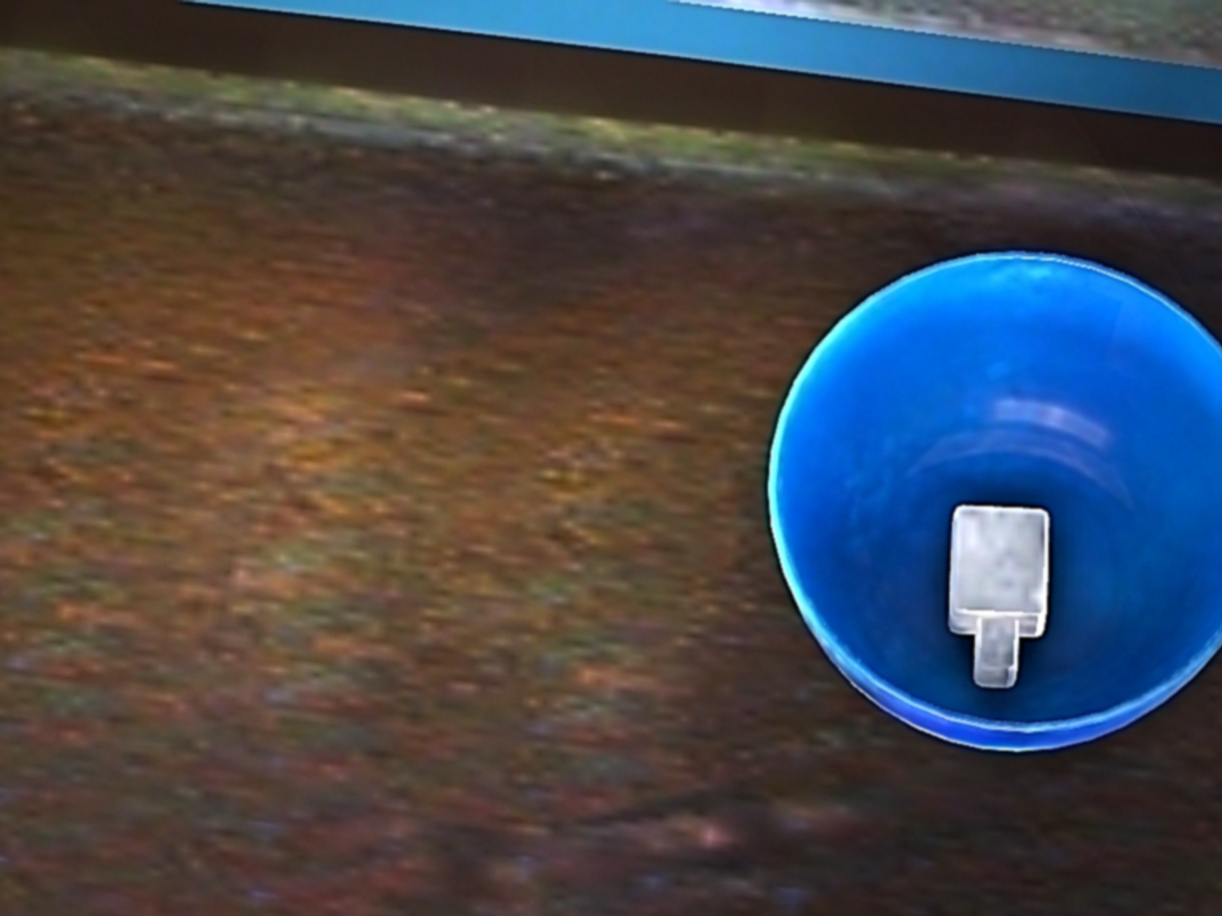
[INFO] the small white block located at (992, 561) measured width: 0.017 m
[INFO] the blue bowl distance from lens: 0.980 m
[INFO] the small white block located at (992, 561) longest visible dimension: 0.033 m
